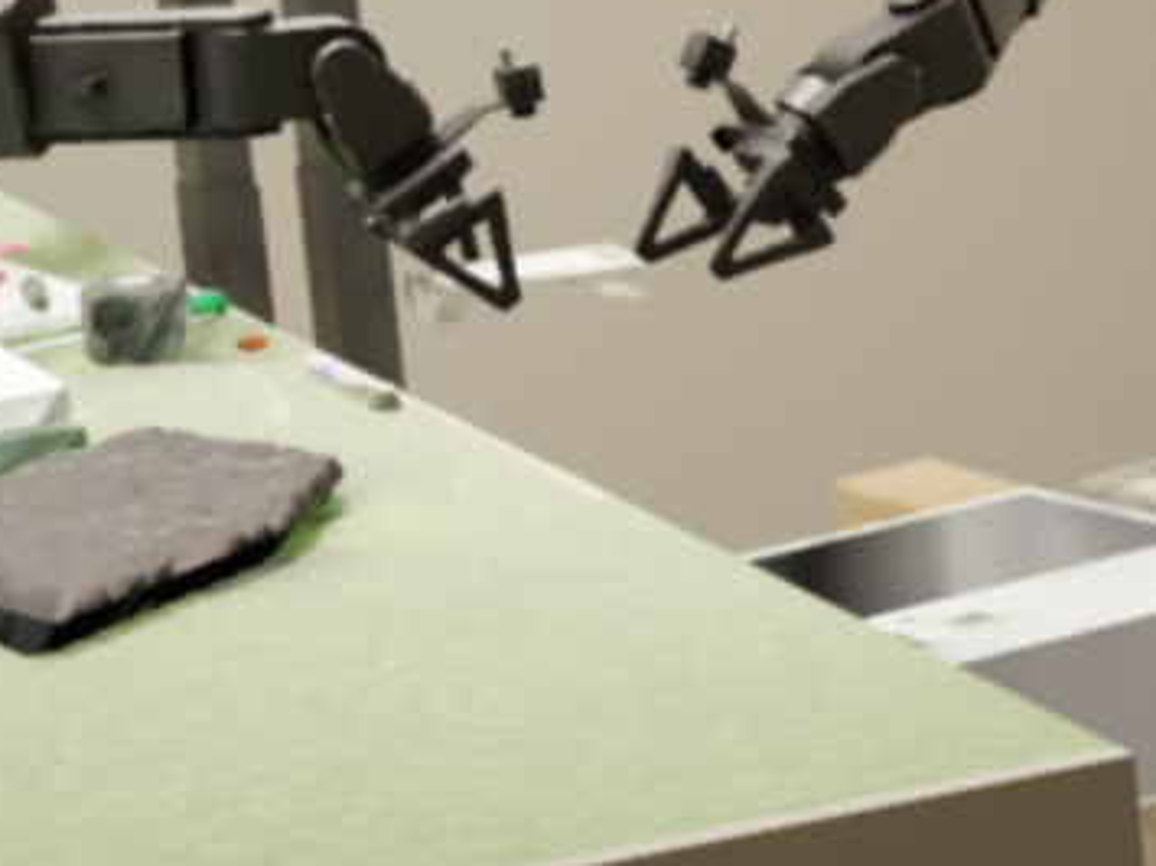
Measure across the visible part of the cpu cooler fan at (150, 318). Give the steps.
True span ≈ 8.4 cm
Edge pixels: (82, 324), (217, 314)
Apparent span = √((217 − 82)² + (324 − 314)²) = 135 px
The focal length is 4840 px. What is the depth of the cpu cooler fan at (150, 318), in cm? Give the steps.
Depth = focal length × true span ÷ apparent span = 4840 × 8.4 ÷ 135 = 301.2 cm
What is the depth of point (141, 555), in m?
2.327
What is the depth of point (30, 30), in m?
3.027
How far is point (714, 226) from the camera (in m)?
3.189
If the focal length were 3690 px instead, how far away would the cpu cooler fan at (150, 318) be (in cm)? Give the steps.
Depth = focal length × true span ÷ apparent span = 3690 × 8.4 ÷ 135 = 229.6 cm
